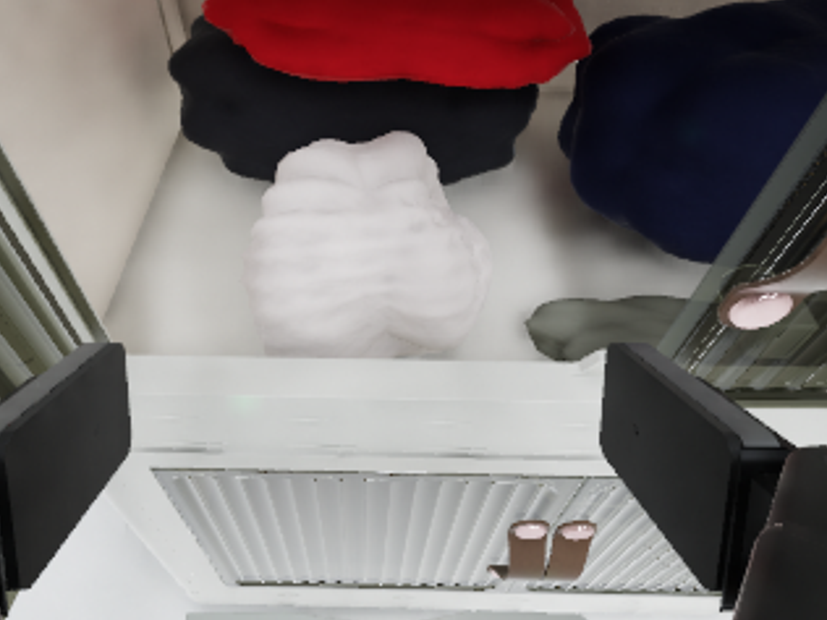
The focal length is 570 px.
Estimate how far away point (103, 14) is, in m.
0.279
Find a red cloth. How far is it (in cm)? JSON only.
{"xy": [454, 35], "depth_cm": 24.6}
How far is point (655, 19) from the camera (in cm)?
29.7
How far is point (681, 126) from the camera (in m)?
0.244
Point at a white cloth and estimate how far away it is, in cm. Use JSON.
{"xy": [315, 255], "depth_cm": 21.2}
